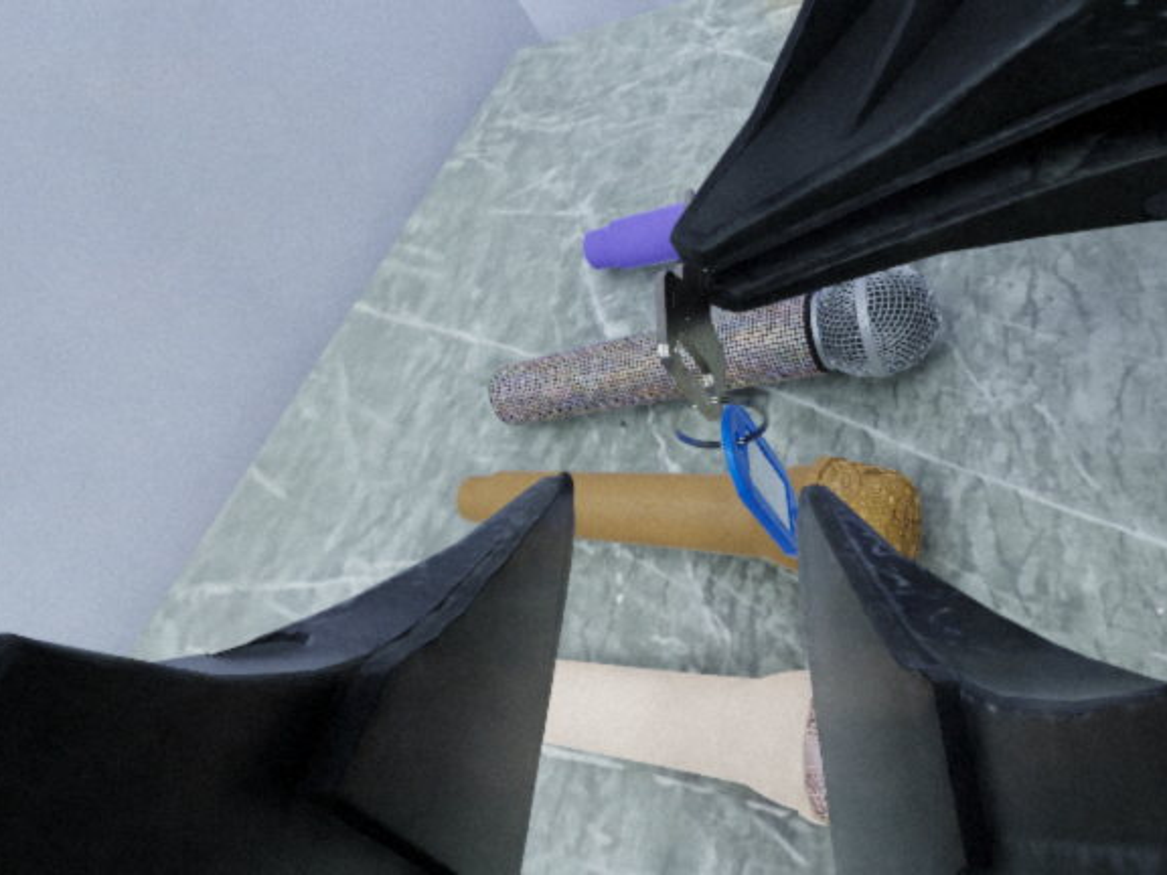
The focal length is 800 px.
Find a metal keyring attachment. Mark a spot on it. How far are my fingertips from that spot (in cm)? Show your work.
Where the fingertips would meet: at (683, 476), depth ≈ 14.4 cm
Metal keyring attachment: at (693, 329), depth ≈ 14.4 cm
Ahead = object depth - fingertip depth = 14.4 - 14.4 = 0.0 cm
Right of the fingertips ≈ 0.2 cm
Down from the fingertips ≈ -2.6 cm
Distance = √(ahead² + right² + down²) = √(0.0² + 0.2² + (-2.6)²) = 2.6 cm
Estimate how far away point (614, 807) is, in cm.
31.3
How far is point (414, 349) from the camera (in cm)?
55.9
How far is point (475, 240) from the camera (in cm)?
60.9
